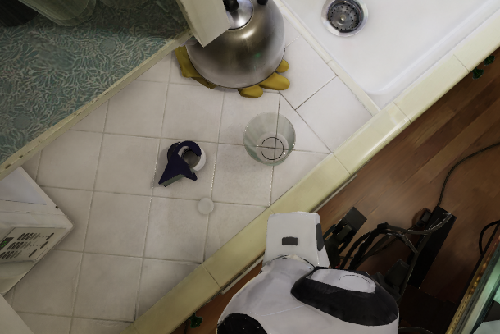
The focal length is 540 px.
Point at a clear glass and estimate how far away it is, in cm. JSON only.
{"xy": [273, 134], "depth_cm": 101.1}
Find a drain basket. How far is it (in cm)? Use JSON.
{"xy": [347, 21], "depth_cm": 131.1}
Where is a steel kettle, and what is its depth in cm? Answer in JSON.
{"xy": [225, 57], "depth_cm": 93.3}
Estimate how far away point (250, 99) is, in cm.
104.4
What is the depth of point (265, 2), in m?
0.949
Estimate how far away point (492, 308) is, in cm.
96.5
